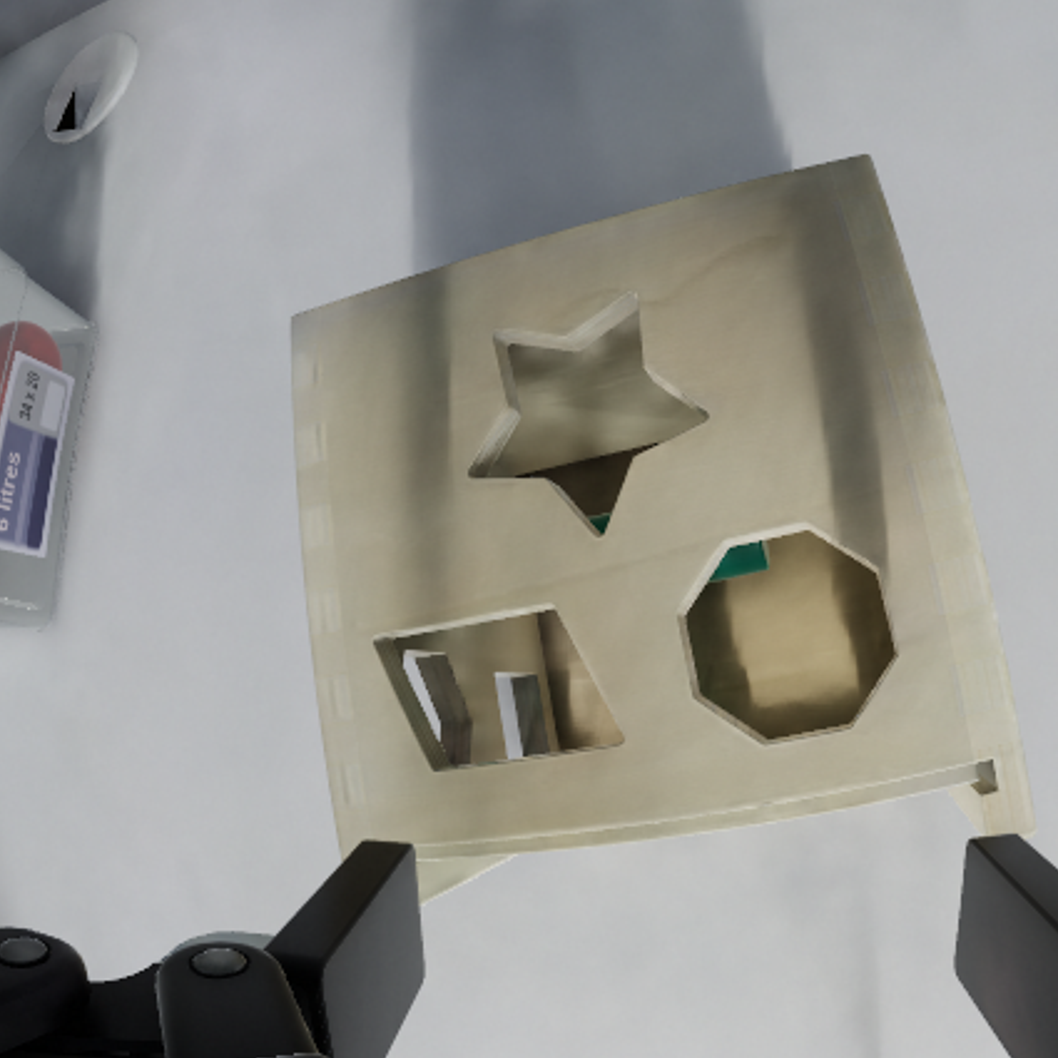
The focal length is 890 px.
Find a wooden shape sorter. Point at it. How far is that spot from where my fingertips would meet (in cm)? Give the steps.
Where the fingertips would meet: at (691, 898), depth ≈ 11.5 cm
Wooden shape sorter: at (787, 394), depth ≈ 17.1 cm
Ahead = object depth − fingertip depth = 17.1 − 11.5 = 5.6 cm
Right of the fingertips ≈ 2.1 cm
Down from the fingertips ≈ -7.4 cm
Total distance = √(ahead² + right² + down²) = √(5.6² + 2.1² + (-7.4)²) = 9.5 cm
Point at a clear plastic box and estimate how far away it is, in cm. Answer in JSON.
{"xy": [3, 499], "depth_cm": 33.4}
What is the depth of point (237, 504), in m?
0.357
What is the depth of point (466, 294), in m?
0.192
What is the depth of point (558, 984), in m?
0.284
